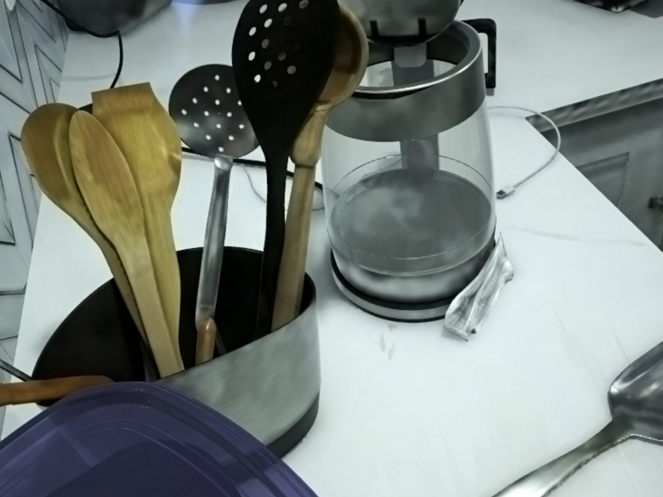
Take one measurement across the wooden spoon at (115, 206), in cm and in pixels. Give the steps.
Actual span ≈ 20.5 cm
Endpoints: (77, 111), (179, 365)
Span in the image = sqrt((179 - 77)^2 + (365 - 111)^2) = 274 px
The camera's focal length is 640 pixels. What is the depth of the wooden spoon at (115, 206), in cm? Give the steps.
Depth = focal length * actual span / span in the image = 640 * 20.5 / 274 = 47.9 cm
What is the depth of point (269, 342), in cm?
42.8
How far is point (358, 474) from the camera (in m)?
0.493
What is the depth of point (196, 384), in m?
0.416
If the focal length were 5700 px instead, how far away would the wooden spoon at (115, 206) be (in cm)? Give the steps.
Depth = focal length * actual span / span in the image = 5700 * 20.5 / 274 = 426.5 cm
